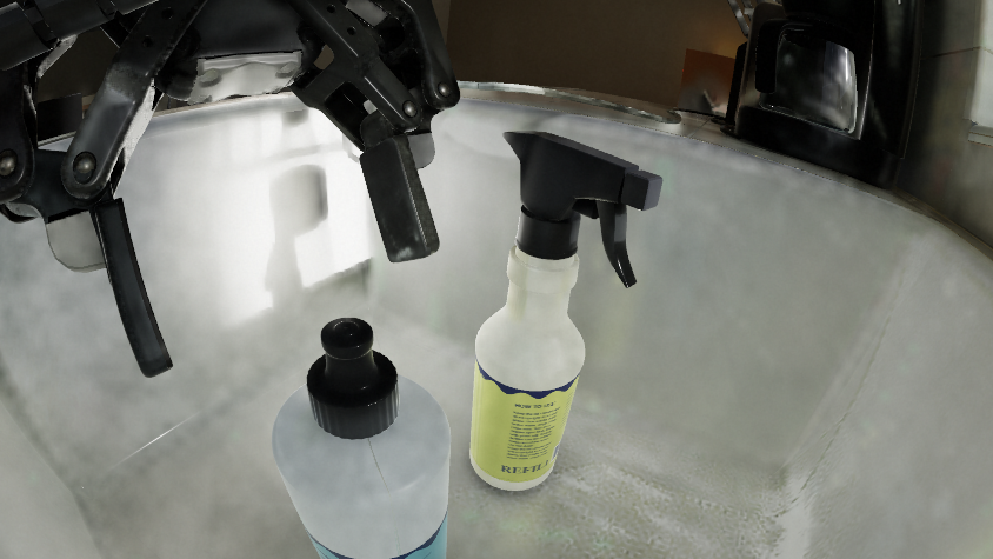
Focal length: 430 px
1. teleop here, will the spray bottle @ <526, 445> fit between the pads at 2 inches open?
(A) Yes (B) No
(B) No
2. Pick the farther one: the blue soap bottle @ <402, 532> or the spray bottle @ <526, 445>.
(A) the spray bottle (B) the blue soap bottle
(A) the spray bottle
